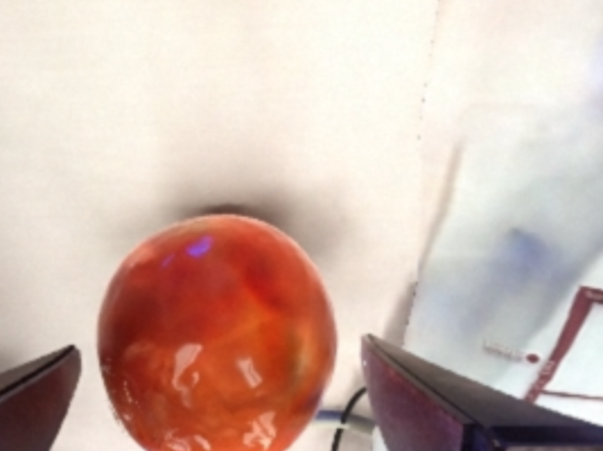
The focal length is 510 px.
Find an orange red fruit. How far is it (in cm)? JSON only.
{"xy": [222, 402], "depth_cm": 13.1}
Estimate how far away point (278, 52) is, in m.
0.15
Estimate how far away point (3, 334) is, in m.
0.23
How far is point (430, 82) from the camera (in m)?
0.15
